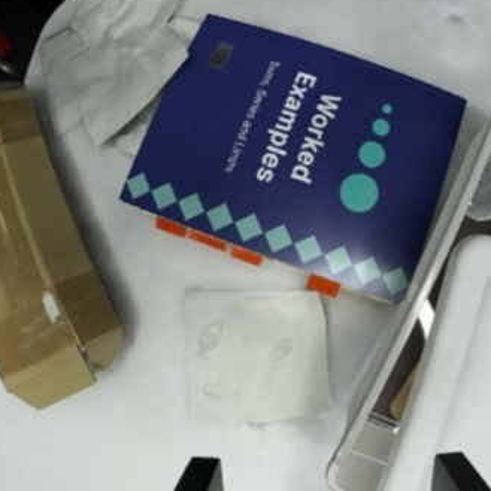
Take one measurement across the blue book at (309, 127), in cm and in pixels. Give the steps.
Real span ≈ 19.2 cm
Edges: (255, 265), (340, 50)
Span in pixels = √((340 − 255)² + (265 − 50)²) = 231 px
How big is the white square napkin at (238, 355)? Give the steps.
Real span ≈ 12.4 cm
Edges: (188, 358), (326, 350)
Span in pixels = √((326 − 188)² + (358 − 350)²) = 138 px
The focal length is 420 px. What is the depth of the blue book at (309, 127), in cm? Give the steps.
Distance from the camera = focal length × real span / span in pixels = 420 × 19.2 / 231 = 34.9 cm
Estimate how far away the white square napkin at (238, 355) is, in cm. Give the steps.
Distance from the camera = focal length × real span / span in pixels = 420 × 12.4 / 138 = 37.7 cm
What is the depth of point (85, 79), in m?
0.360
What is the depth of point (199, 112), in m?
0.321
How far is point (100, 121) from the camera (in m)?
0.348
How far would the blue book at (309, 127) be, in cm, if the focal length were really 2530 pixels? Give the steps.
Distance from the camera = focal length × real span / span in pixels = 2530 × 19.2 / 231 = 210.3 cm
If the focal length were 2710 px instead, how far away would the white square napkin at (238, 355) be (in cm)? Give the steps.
Distance from the camera = focal length × real span / span in pixels = 2710 × 12.4 / 138 = 243.5 cm
